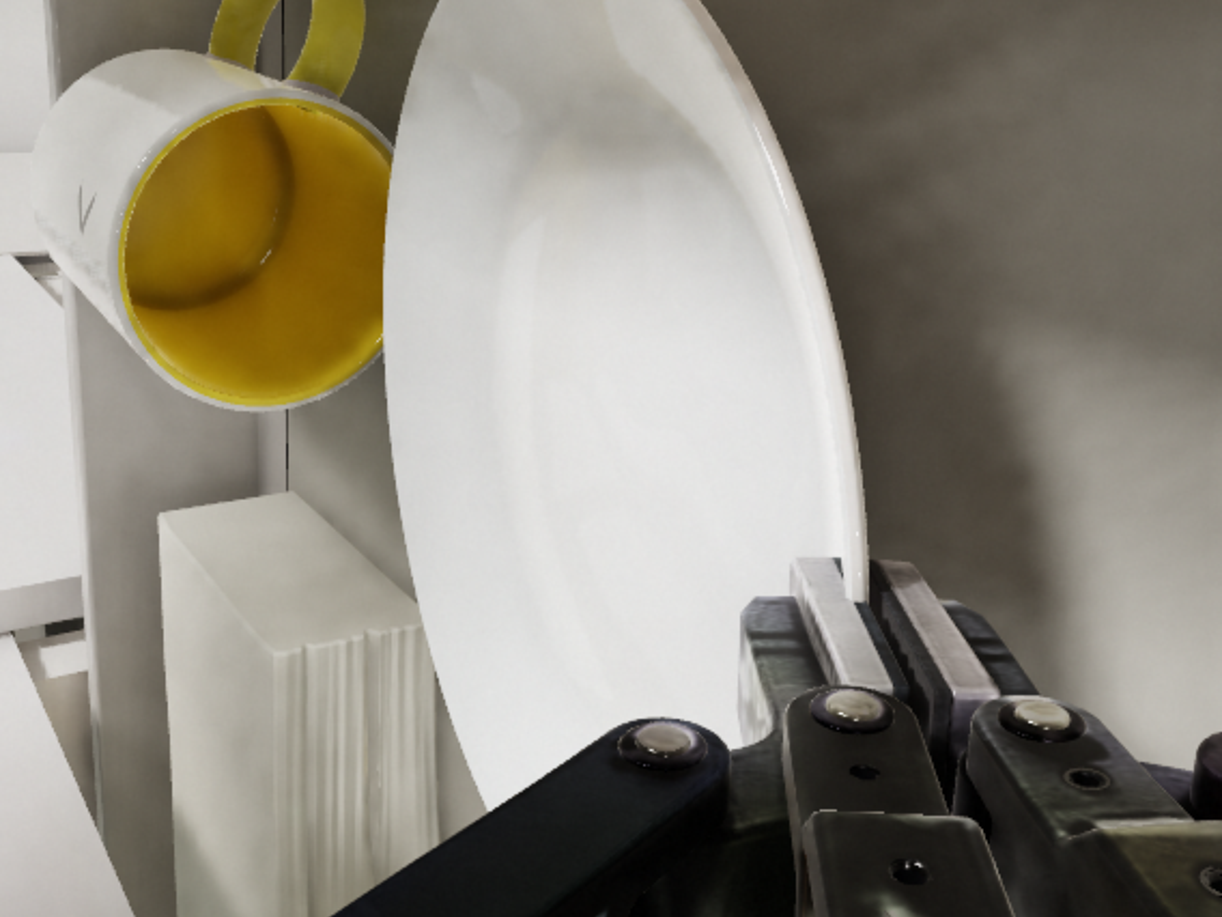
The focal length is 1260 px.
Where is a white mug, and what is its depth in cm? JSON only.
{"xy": [278, 186], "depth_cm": 40.2}
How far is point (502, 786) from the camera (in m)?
0.278
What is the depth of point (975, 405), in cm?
18.8
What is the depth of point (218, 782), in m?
0.395
